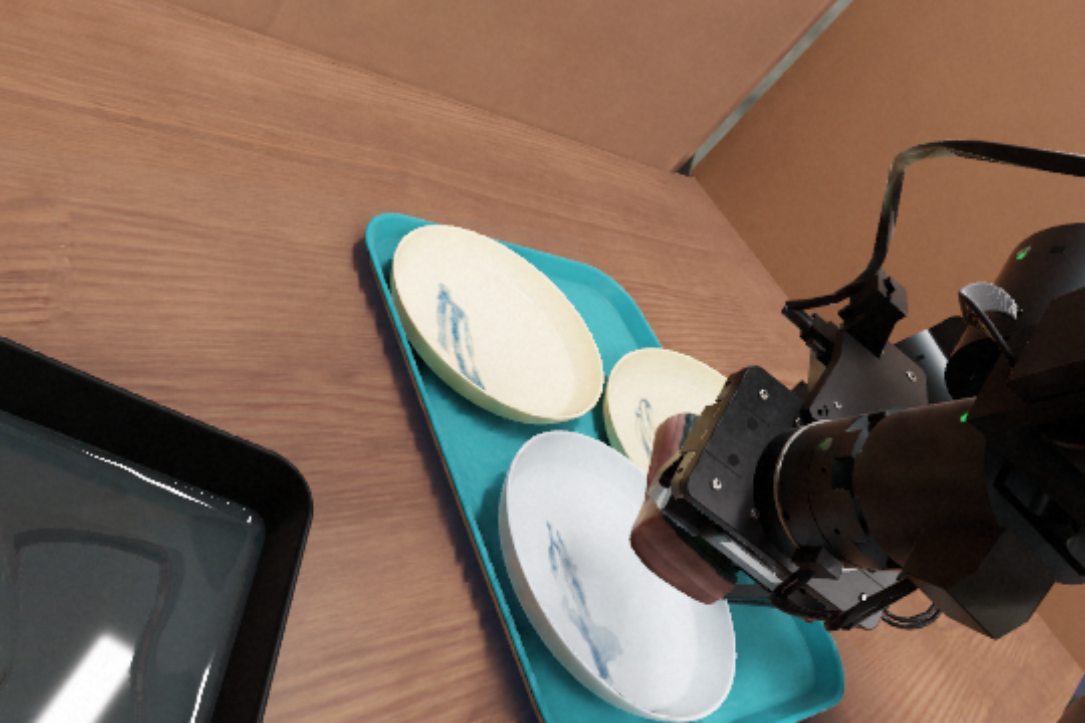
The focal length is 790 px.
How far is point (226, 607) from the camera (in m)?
0.330
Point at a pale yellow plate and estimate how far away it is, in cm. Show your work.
Position in the image: (467, 304)
Endpoints: (398, 245), (588, 411)
Apparent span = sqrt((588 - 398)**2 + (411 - 245)**2) = 252 px
Physical span ~ 18.3 cm
Distance from the camera = focal length * physical span / apparent span = 790 * 18.3 / 252 = 57.4 cm
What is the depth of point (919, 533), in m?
0.243
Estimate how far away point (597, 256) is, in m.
0.812
